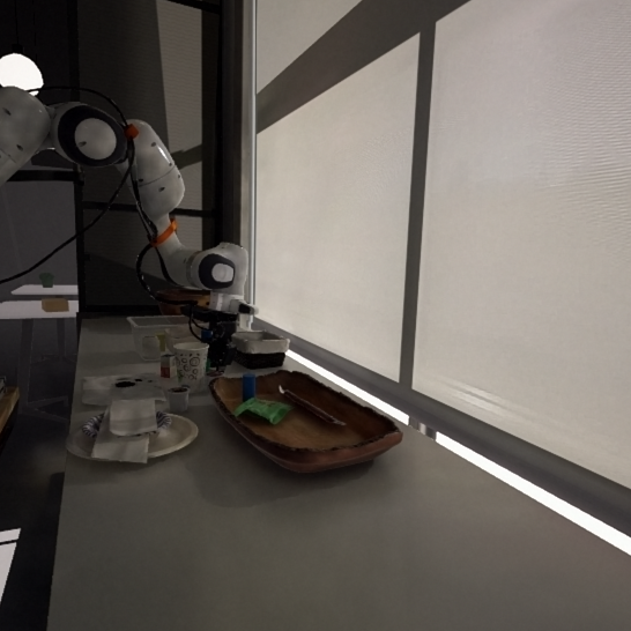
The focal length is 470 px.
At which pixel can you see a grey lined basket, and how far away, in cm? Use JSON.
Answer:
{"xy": [272, 348], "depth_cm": 141.5}

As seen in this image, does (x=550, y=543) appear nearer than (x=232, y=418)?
Yes

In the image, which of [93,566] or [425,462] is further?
[425,462]

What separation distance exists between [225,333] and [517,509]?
31.69 inches

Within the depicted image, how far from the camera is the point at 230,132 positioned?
2.259 m

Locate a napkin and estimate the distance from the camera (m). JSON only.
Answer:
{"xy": [103, 443], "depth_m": 0.760}

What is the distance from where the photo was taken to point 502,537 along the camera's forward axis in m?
0.600

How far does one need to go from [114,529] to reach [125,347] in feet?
3.757

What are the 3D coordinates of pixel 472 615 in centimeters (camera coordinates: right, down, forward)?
(16.0, 30.7, 46.6)

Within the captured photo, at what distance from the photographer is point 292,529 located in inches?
23.77

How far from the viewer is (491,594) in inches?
19.54

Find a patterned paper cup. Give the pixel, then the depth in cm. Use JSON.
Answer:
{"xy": [193, 358], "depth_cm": 113.8}

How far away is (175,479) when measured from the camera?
0.728m

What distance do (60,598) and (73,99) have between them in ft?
7.287

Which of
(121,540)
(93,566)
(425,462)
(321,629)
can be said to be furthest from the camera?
(425,462)

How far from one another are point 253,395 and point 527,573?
66.0 cm

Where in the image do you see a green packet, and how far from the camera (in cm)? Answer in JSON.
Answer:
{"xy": [269, 411], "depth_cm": 94.3}

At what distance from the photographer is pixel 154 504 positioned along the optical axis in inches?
25.75

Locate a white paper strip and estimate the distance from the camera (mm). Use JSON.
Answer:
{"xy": [120, 423], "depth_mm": 826}

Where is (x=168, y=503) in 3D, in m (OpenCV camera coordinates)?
(-0.209, 0.267, 0.658)

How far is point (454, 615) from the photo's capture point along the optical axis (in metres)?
0.465

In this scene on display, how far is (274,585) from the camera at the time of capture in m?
0.501
